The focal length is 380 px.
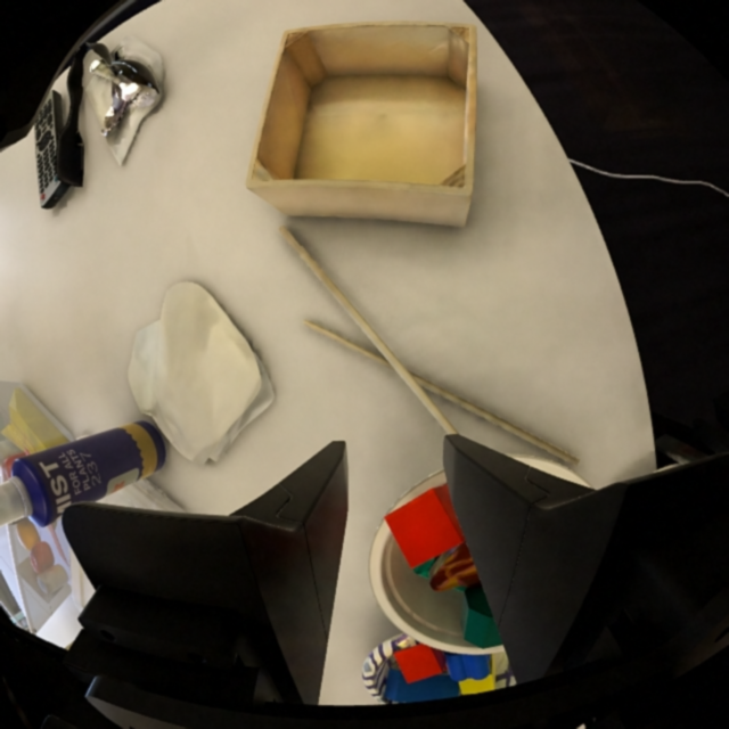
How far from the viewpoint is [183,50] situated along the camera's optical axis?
266 mm

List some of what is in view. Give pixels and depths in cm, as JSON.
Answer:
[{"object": "open light wooden box", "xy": [395, 129], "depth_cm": 23.4}, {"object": "blue spray bottle", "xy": [100, 461], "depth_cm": 22.3}, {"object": "white napkin", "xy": [191, 343], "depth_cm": 27.2}]

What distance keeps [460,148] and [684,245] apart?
1.088m

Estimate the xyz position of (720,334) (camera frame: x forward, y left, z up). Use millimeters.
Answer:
(797, -1117, 95)

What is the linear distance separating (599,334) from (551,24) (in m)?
1.371

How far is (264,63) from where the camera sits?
252 mm

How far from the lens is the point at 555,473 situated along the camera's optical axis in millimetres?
182

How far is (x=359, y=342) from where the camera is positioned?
0.845 ft

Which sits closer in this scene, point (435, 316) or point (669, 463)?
point (435, 316)

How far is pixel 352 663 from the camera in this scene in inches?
11.30

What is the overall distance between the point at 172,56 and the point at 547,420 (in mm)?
500

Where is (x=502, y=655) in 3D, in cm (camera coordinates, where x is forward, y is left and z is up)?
(25.3, -12.6, -26.5)

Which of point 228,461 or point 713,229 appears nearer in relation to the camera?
point 228,461

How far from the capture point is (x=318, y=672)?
58mm

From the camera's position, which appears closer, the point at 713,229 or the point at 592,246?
the point at 592,246

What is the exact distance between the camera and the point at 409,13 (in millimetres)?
223

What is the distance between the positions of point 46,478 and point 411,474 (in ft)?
0.836

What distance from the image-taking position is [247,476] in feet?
0.936
